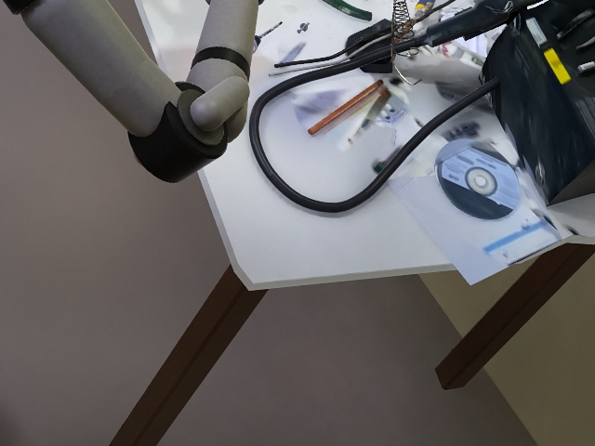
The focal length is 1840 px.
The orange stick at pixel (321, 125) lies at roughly 2.29 meters from the camera.
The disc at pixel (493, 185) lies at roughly 2.35 meters from the camera.
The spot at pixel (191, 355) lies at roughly 2.41 meters from the camera.
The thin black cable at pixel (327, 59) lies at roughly 2.36 meters from the camera.
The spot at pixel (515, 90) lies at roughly 2.37 meters from the camera.
